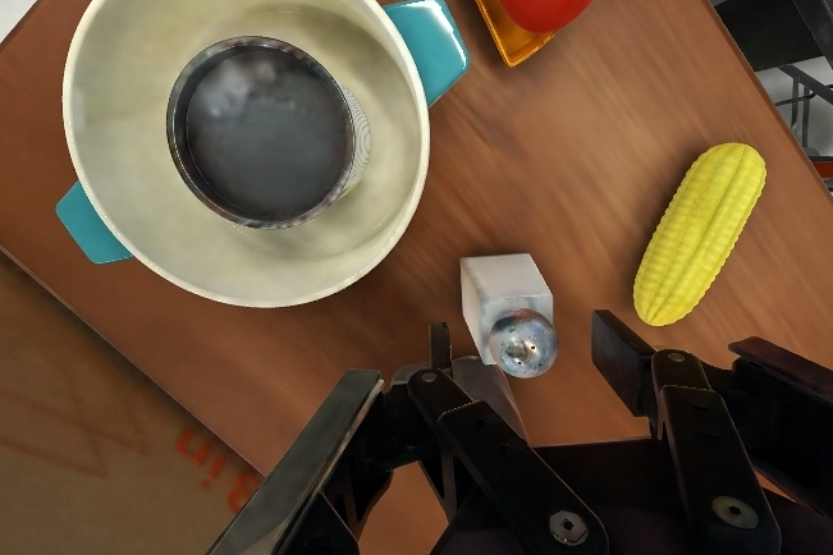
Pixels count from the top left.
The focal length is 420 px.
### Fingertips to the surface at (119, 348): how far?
21.7 cm

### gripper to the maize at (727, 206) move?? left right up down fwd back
Right by 9.5 cm, then up by 4.7 cm, then forward by 2.7 cm

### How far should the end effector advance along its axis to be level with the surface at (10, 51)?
5.9 cm

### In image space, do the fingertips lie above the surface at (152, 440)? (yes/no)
Yes

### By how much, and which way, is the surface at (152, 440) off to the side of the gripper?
Left by 18.2 cm

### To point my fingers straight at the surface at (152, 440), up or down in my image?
Down

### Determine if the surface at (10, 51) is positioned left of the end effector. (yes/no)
Yes

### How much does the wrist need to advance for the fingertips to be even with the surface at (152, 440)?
4.0 cm

